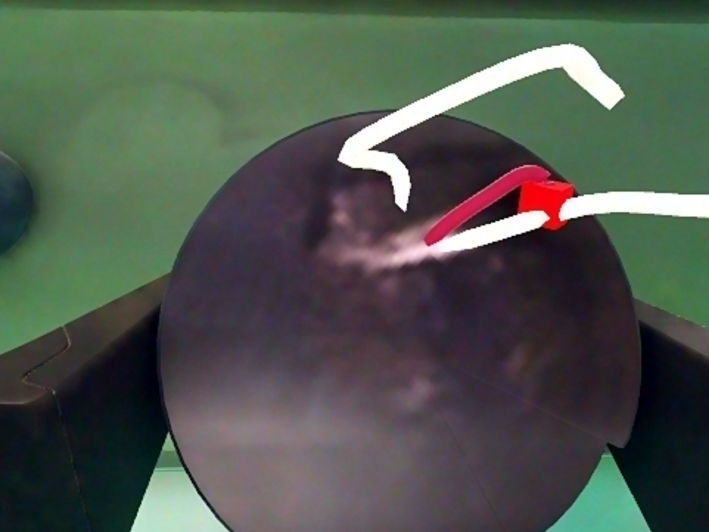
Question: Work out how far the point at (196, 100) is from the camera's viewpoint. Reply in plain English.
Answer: Estimated at 32.8 cm.

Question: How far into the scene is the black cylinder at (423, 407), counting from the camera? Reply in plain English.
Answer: 7.7 cm, roughly.

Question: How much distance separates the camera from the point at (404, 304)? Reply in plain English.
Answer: The depth is 7.8 cm.

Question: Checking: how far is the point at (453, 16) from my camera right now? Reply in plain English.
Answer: I'd estimate 35.2 cm.

